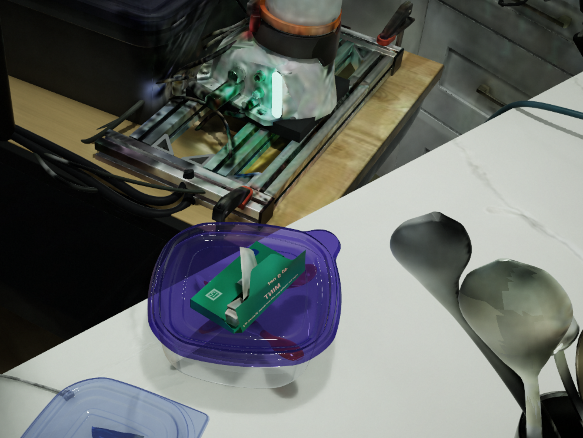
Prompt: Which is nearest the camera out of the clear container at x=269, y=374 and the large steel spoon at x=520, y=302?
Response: Of the clear container at x=269, y=374 and the large steel spoon at x=520, y=302, nearest the camera position is the large steel spoon.

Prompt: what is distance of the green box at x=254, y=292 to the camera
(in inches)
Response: The depth at the green box at x=254, y=292 is 30 inches.

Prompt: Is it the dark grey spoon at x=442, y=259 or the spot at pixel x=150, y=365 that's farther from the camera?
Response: Measured from the camera, the farther of the dark grey spoon at x=442, y=259 and the spot at pixel x=150, y=365 is the spot at pixel x=150, y=365.

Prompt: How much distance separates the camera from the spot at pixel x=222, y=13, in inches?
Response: The spot at pixel x=222, y=13 is at a depth of 55 inches.

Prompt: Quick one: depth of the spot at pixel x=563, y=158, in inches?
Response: The spot at pixel x=563, y=158 is at a depth of 43 inches.

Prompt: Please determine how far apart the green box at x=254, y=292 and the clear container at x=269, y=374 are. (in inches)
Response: The distance from the green box at x=254, y=292 to the clear container at x=269, y=374 is 3 inches.

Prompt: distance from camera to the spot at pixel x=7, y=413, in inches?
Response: The image puts the spot at pixel x=7, y=413 at a depth of 30 inches.

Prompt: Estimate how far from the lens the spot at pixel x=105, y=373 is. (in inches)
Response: The spot at pixel x=105, y=373 is at a depth of 31 inches.

